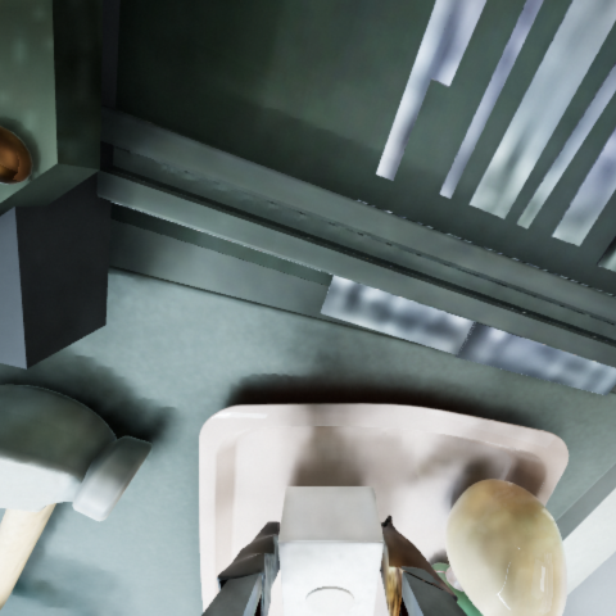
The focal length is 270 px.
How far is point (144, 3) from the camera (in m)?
0.068
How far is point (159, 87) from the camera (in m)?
0.074
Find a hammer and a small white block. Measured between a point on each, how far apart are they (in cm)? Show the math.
Hammer: pixel (21, 460), depth ~ 8.4 cm
Small white block: pixel (338, 583), depth ~ 10.0 cm
Difference across the image ~ 11.4 cm
Depth difference = 10.0 - 8.4 = 1.6 cm
Distance = sqrt(difference across the image**2 + depth difference**2) = sqrt(11.4**2 + 1.6**2) = 11.5 cm
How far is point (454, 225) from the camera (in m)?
0.088
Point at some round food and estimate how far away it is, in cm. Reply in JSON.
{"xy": [496, 552], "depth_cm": 9.6}
